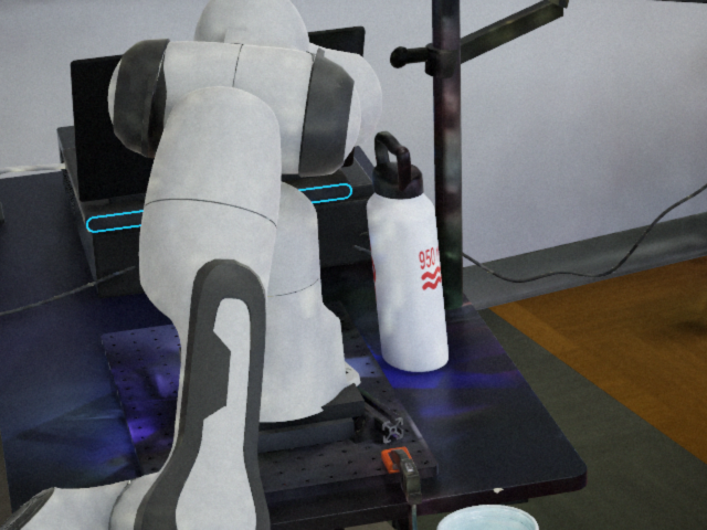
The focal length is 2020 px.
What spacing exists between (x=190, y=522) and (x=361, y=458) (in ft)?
2.249

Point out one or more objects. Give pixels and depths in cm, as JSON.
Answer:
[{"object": "white water bottle", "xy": [405, 243], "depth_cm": 228.9}]

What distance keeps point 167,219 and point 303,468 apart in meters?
0.589

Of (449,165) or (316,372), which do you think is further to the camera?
(449,165)

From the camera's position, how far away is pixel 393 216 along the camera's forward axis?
2281mm

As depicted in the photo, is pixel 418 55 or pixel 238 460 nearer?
pixel 238 460

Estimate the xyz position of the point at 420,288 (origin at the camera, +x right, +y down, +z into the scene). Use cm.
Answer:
(7.7, 2.7, 231.2)

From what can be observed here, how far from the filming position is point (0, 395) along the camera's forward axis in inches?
92.75

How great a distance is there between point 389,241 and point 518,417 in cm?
25.0

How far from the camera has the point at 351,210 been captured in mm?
2639

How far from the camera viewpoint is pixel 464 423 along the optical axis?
223.2 cm

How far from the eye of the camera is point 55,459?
7.222 ft

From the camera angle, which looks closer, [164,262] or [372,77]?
[164,262]

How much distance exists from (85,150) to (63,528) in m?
1.009

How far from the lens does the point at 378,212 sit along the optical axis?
2294mm

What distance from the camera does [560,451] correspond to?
7.092 ft

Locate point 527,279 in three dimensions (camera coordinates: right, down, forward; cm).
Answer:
(22.9, 2.0, 266.1)

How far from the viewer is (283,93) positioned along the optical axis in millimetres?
1713
